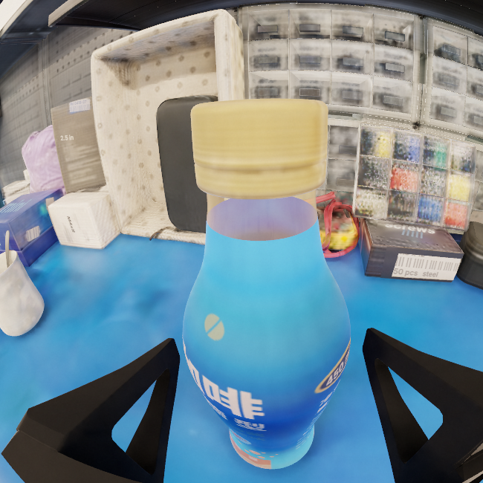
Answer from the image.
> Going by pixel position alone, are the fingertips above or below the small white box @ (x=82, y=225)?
below
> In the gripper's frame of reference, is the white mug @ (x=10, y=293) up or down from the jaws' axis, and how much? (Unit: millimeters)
40 down
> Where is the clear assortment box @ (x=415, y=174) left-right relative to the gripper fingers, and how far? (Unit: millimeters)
211 right
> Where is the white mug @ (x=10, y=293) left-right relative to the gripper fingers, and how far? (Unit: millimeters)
315 left
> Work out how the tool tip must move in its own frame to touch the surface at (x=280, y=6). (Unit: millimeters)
24 right; 316 up; 282 forward
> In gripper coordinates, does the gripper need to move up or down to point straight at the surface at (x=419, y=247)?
down
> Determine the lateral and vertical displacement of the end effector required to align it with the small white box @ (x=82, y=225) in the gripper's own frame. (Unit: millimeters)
329 left; 17 down
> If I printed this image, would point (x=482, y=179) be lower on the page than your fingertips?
no
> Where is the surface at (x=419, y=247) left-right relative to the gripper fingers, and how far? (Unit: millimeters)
199 right
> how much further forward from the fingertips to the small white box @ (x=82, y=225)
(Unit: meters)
0.282
